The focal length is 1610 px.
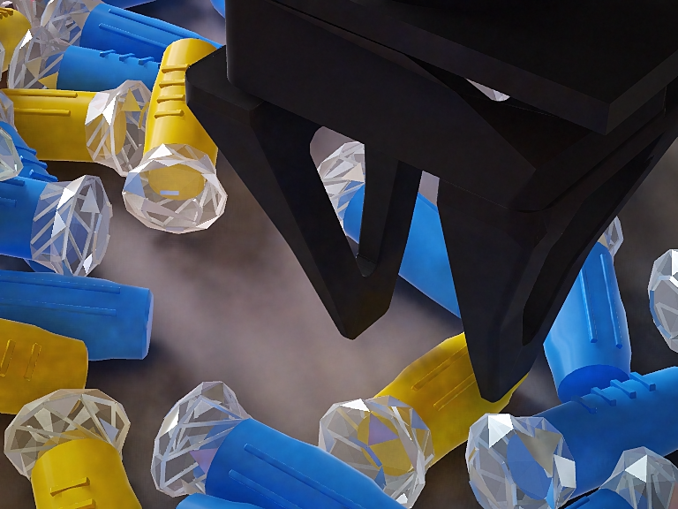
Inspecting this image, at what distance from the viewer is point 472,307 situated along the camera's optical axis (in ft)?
1.014

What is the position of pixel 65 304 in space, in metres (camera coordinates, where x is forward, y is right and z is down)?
(0.369, -0.063, 0.011)

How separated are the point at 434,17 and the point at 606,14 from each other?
0.095 ft

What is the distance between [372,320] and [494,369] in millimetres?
42

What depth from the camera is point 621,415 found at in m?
0.337

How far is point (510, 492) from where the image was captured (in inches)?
12.79

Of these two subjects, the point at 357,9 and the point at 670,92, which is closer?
the point at 357,9

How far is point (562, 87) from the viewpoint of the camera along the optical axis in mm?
253

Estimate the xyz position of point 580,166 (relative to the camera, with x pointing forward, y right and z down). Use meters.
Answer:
(0.278, 0.042, -0.015)

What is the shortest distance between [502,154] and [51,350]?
0.129 metres

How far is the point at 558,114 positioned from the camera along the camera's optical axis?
0.256 m

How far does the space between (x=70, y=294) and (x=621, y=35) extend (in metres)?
0.158

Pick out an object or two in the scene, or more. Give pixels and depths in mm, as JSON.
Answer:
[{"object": "yellow capped tube", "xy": [72, 473], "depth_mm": 323}]

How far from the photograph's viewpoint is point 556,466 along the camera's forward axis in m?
0.325

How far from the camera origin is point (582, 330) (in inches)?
14.22

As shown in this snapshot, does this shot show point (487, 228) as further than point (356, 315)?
No

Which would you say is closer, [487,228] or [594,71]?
[594,71]

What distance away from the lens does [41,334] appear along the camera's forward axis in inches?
14.06
